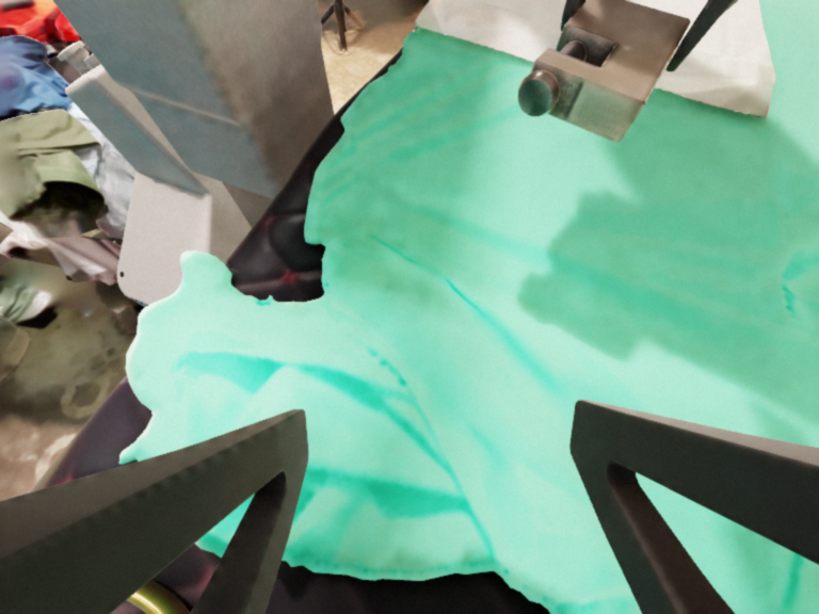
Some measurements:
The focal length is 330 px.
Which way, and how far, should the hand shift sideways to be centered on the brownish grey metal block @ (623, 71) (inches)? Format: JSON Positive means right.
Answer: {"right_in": 3.1}
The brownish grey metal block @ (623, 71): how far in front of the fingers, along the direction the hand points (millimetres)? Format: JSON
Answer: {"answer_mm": 81}
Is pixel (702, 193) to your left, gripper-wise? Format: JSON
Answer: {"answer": false}
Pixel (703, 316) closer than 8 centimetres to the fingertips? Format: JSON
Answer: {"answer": false}
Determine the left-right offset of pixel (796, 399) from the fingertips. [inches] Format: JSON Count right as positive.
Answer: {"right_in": 6.9}
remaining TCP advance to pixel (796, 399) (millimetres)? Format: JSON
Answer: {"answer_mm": 70}
